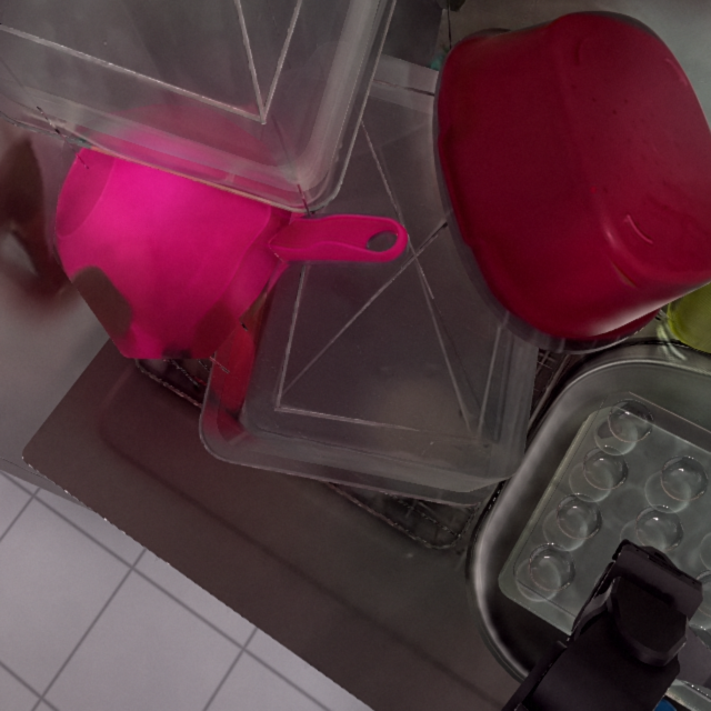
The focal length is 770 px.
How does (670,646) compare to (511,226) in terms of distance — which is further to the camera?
(670,646)

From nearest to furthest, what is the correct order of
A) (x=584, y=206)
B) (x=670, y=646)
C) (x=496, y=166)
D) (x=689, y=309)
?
(x=584, y=206) < (x=496, y=166) < (x=670, y=646) < (x=689, y=309)

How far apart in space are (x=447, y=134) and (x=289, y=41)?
0.145 meters

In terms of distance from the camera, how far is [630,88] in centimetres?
49.5

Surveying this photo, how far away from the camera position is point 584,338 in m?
0.492

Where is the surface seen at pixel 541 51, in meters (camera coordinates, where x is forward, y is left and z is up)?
(0.474, -0.115, 0.188)

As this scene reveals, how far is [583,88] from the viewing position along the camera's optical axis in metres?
0.471

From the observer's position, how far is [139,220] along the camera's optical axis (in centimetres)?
45.1

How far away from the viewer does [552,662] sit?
1.565 feet

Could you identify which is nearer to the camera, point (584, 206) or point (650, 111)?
point (584, 206)

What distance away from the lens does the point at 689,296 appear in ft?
2.120

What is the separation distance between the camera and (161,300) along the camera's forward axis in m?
0.456

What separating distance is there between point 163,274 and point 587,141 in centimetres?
26.1

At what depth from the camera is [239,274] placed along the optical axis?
0.470 meters

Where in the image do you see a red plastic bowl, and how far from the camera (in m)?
[611, 107], 0.478 m

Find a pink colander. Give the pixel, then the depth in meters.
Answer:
[207,256], 0.456 meters

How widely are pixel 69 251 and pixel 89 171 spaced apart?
0.054 metres

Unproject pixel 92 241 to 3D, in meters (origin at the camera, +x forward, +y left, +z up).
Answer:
(0.488, 0.167, 0.072)

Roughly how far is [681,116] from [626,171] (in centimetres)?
9.0
